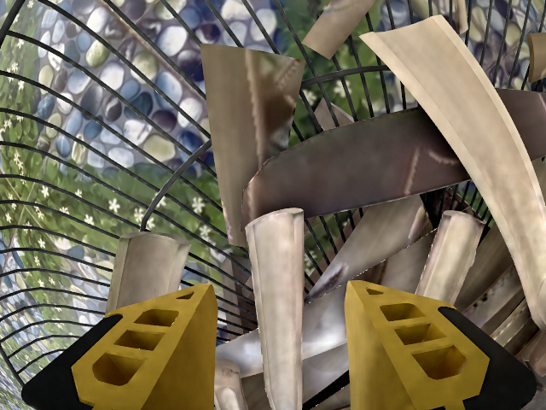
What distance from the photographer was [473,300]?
12.2 cm

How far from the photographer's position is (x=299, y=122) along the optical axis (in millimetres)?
360

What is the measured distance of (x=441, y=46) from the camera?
0.071m

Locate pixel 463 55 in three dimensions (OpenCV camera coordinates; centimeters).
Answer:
(6.2, -4.9, 6.7)

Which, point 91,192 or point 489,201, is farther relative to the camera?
point 91,192

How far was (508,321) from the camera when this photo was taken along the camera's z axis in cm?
11.1

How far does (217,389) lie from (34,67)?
56.9 centimetres

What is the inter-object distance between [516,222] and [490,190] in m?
0.028

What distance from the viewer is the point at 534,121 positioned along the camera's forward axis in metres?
0.080

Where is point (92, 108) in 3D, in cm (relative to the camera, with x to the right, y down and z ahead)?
(-28.2, -15.0, 35.8)

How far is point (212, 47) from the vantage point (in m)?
0.083

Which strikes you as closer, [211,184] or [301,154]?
[301,154]

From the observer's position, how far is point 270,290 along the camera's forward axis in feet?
0.347

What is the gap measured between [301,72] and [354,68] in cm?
2.2

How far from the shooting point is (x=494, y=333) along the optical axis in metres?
0.116

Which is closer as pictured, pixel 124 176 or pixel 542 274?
pixel 542 274
